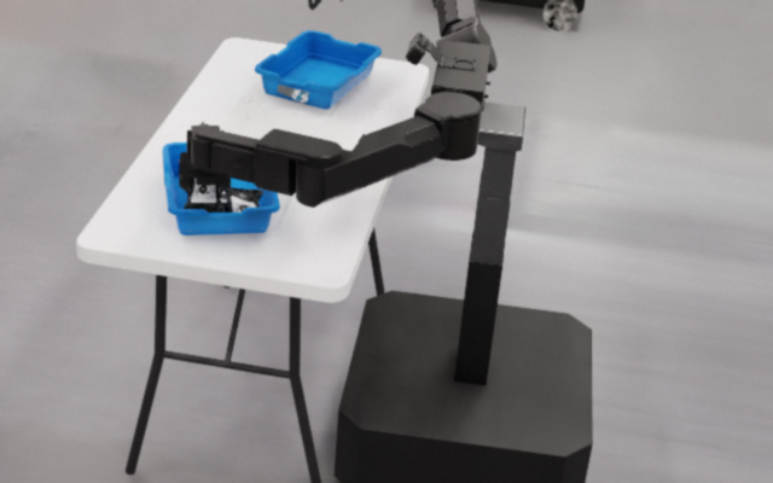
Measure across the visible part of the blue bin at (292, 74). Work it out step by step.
Real size ≈ 26.4 cm
Opposite edges: (267, 56), (363, 80)
Apparent size = √((363 − 267)² + (80 − 56)²) = 99 px
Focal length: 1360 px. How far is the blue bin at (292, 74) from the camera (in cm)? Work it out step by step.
Distance from the camera = focal length × real size / apparent size = 1360 × 26.4 / 99 = 362.7 cm
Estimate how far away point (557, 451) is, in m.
3.169
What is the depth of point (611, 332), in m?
4.041
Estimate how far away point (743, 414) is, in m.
3.743
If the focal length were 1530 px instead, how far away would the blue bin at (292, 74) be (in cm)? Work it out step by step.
Distance from the camera = focal length × real size / apparent size = 1530 × 26.4 / 99 = 408.0 cm
